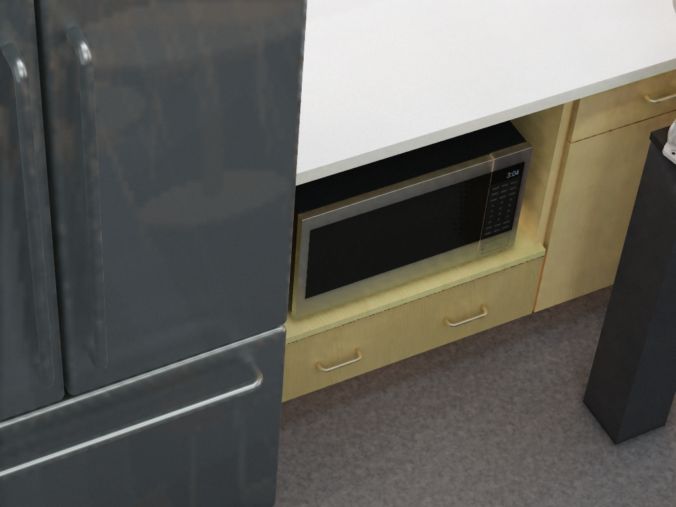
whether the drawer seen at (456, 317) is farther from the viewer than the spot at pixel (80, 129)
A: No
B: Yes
B
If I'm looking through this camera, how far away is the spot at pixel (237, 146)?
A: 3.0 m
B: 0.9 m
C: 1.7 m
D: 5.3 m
A
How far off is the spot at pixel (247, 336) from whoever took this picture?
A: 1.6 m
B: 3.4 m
B
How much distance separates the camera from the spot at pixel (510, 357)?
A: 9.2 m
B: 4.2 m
B
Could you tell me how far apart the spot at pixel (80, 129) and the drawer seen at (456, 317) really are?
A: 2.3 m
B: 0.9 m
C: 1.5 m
C
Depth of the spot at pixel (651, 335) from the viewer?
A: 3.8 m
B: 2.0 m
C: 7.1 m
A
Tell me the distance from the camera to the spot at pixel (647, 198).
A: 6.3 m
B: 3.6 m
B
